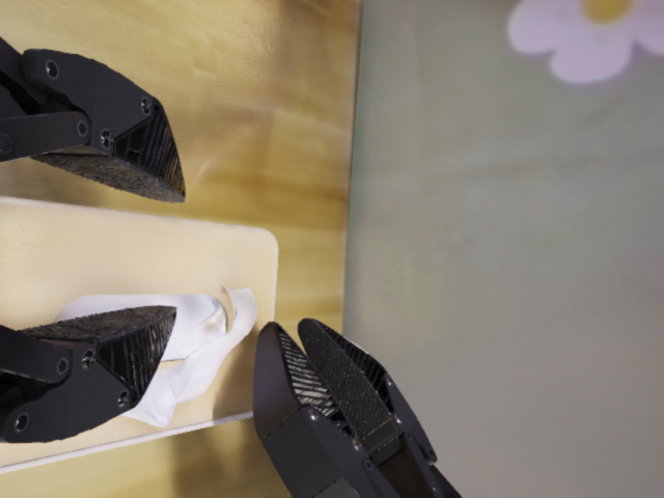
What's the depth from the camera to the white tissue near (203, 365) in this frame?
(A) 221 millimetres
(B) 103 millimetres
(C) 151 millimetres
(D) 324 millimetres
A
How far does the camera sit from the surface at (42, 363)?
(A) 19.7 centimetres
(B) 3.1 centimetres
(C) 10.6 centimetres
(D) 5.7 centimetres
C
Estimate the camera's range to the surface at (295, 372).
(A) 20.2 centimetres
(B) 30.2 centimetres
A
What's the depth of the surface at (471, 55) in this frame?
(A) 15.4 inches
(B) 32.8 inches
A
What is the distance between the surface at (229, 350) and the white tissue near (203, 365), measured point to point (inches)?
0.6 inches
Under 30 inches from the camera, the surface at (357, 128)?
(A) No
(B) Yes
B
